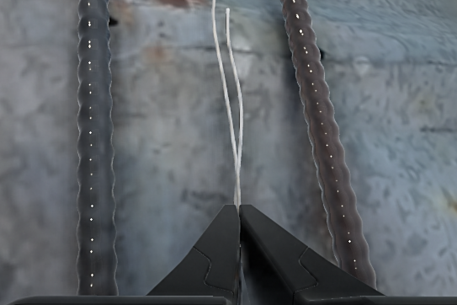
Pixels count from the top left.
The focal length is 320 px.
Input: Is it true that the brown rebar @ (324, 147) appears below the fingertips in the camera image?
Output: no
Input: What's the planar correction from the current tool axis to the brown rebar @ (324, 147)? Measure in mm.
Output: 34 mm right; 21 mm up
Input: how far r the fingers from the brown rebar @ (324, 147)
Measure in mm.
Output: 43 mm
